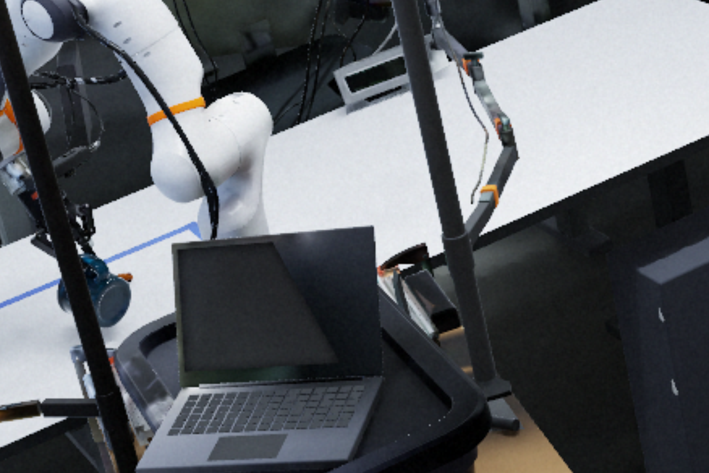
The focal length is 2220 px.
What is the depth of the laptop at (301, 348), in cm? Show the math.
Real size ~ 30.4 cm
Edges: (178, 354), (381, 345)
Size in pixels = sqrt((381 - 178)**2 + (354 - 345)**2) = 203 px
Distance = focal length * real size / size in pixels = 2220 * 30.4 / 203 = 332.5 cm
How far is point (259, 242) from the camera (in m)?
3.143
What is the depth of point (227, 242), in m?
3.160
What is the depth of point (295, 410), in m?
3.051
